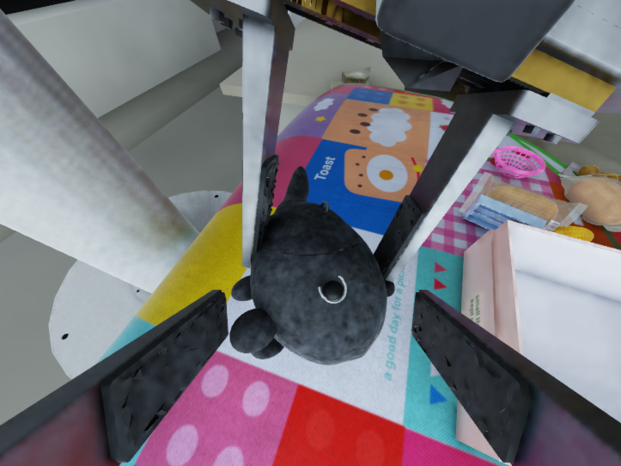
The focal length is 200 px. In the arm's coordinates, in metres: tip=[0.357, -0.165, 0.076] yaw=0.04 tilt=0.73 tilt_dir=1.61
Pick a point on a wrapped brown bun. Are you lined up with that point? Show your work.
Wrapped brown bun: pixel (615, 213)
Going straight down, the gripper lands at: (320, 325)
Offset right in the picture ≈ 0.372 m
Offset up in the picture ≈ 0.147 m
Picture right, in the arm's axes = (cos(yaw), sin(yaw)) = (cos(0.04), sin(0.04)) = (0.999, 0.040)
Picture up, in the arm's axes = (-sin(yaw), cos(yaw)) = (-0.040, 0.999)
Move = offset right × picture right + offset up × picture up = 0.372 × (0.999, 0.040) + 0.147 × (-0.040, 0.999) = (0.366, 0.162) m
New position = tip + move = (0.357, -0.165) + (0.366, 0.162) = (0.723, -0.003) m
Distance to move = √(0.366² + 0.162²) = 0.400 m
Lined up (within 0.02 m)? 0.400 ≥ 0.02, so no
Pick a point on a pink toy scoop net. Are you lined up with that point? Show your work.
Pink toy scoop net: pixel (502, 162)
Going straight down, the gripper lands at: (320, 325)
Offset right in the picture ≈ 0.279 m
Offset up in the picture ≈ 0.254 m
Picture right, in the arm's axes = (cos(yaw), sin(yaw)) = (cos(0.04), sin(0.04)) = (0.999, 0.040)
Picture up, in the arm's axes = (-sin(yaw), cos(yaw)) = (-0.040, 0.999)
Move = offset right × picture right + offset up × picture up = 0.279 × (0.999, 0.040) + 0.254 × (-0.040, 0.999) = (0.269, 0.265) m
New position = tip + move = (0.357, -0.165) + (0.269, 0.265) = (0.626, 0.100) m
Distance to move = √(0.269² + 0.265²) = 0.378 m
Lined up (within 0.02 m)? 0.378 ≥ 0.02, so no
